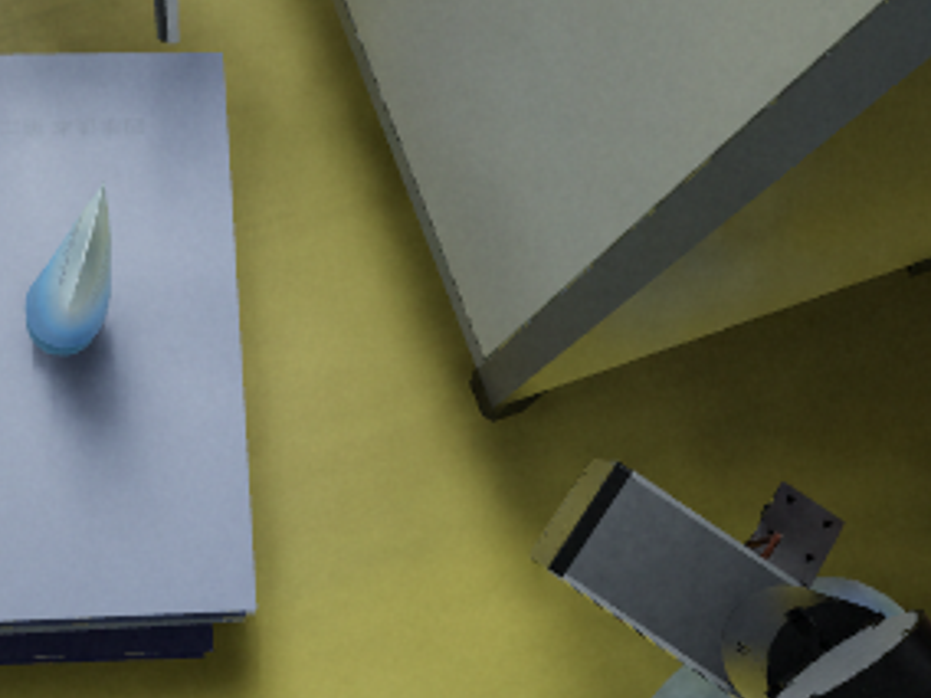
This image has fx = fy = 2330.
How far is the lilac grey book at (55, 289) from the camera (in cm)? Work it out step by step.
Real span ≈ 24.9 cm
Edge pixels: (51, 55), (61, 625)
Span in pixels = √((61 − 51)² + (625 − 55)²) = 570 px
Distance from the camera = focal length × real span / span in pixels = 2330 × 24.9 / 570 = 101.8 cm
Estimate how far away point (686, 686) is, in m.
1.02
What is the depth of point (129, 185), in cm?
102.4
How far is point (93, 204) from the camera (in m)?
0.89
